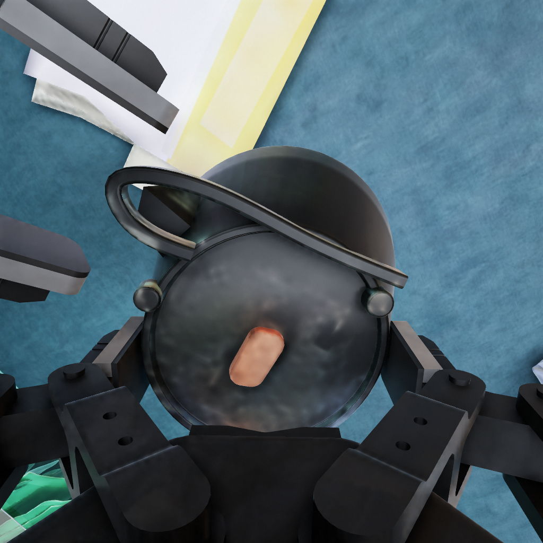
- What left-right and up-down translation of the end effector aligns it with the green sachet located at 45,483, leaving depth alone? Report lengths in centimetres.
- 15.9 cm to the left and 15.9 cm down
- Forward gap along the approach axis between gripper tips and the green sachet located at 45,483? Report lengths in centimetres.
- 10.5 cm
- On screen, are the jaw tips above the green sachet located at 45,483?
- yes
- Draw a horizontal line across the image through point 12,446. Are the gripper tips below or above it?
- above
